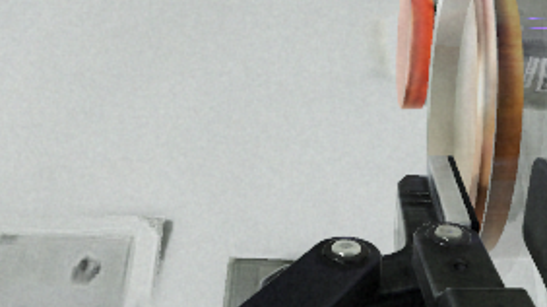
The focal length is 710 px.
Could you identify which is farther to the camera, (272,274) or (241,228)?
(241,228)

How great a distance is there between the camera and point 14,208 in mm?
610

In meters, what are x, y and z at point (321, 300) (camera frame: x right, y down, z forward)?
(0.007, 0.022, 0.105)

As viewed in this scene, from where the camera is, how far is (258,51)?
0.684m

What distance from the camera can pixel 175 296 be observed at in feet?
1.849

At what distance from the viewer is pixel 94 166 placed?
2.058 feet

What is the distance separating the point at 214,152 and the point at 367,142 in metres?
0.136

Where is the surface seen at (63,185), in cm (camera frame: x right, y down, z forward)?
(-17.7, 2.7, 61.9)

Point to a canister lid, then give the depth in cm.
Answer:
(418, 6), 34.5 cm

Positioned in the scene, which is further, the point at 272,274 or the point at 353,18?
the point at 353,18

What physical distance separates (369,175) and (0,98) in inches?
13.55

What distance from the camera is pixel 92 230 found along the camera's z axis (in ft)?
1.942

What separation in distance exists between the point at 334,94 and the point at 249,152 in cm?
9.9

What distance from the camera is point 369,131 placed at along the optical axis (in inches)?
24.87

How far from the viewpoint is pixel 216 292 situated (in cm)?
56.3

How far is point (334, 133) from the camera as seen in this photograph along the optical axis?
633mm

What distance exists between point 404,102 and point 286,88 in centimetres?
30.0

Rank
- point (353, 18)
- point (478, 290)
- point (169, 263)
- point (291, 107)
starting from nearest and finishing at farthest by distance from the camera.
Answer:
1. point (478, 290)
2. point (169, 263)
3. point (291, 107)
4. point (353, 18)
